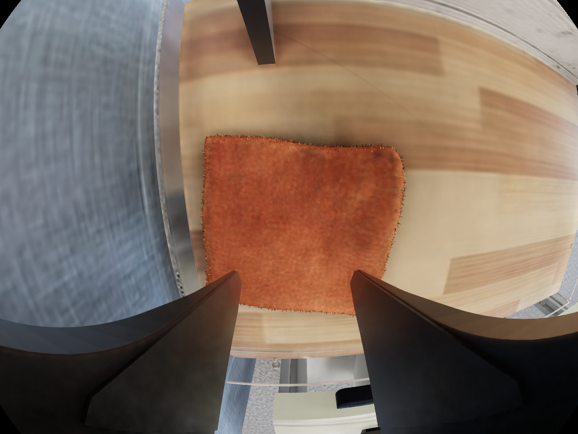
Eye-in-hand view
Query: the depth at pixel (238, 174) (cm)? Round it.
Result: 12 centimetres
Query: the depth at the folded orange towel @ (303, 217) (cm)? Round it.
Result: 12 centimetres
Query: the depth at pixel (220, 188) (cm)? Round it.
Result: 12 centimetres
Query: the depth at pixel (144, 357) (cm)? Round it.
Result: 3 centimetres
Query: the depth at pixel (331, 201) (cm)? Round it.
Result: 11 centimetres
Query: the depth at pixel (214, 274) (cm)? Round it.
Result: 14 centimetres
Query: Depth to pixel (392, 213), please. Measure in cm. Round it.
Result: 10 centimetres
